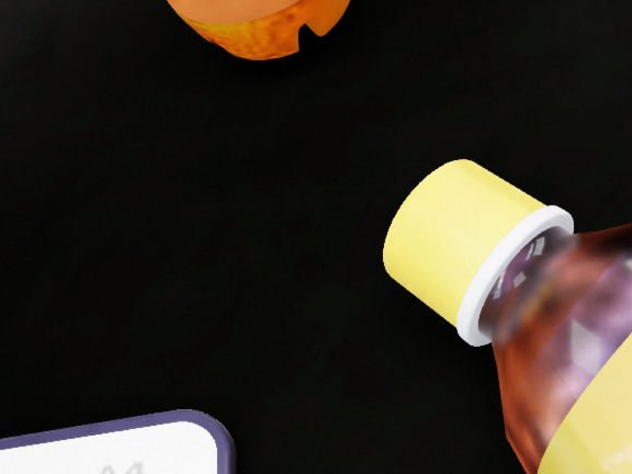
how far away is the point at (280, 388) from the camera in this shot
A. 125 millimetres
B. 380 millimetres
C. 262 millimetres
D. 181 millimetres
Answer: D.
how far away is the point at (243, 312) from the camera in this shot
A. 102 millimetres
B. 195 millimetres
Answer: B.
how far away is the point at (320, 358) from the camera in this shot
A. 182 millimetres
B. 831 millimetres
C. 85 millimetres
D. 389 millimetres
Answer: A.
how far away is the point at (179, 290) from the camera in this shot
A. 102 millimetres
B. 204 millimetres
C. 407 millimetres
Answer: B.
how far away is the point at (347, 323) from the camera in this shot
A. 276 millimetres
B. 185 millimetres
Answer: B.
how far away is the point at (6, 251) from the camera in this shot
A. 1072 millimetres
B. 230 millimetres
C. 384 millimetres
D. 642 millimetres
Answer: B.
